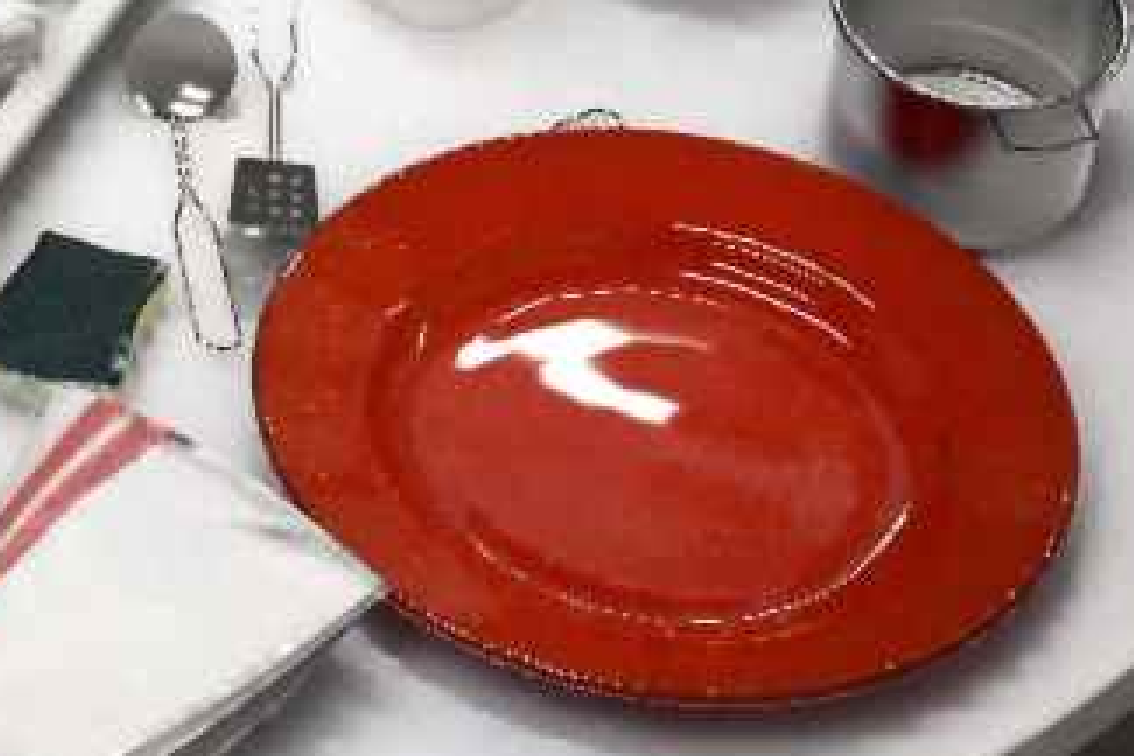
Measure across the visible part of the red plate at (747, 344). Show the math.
Actual size ~ 25.9 cm
Opposite edges: (255, 334), (1077, 499)
Size in pixels = sqrt((1077 - 255)**2 + (499 - 334)**2) = 838 px
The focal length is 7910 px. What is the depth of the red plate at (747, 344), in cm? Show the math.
Distance from the camera = focal length * actual size / size in pixels = 7910 * 25.9 / 838 = 244.5 cm
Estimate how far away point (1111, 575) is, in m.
2.44
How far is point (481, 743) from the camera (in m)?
2.36
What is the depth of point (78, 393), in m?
2.40
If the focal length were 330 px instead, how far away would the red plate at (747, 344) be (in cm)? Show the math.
Distance from the camera = focal length * actual size / size in pixels = 330 * 25.9 / 838 = 10.2 cm
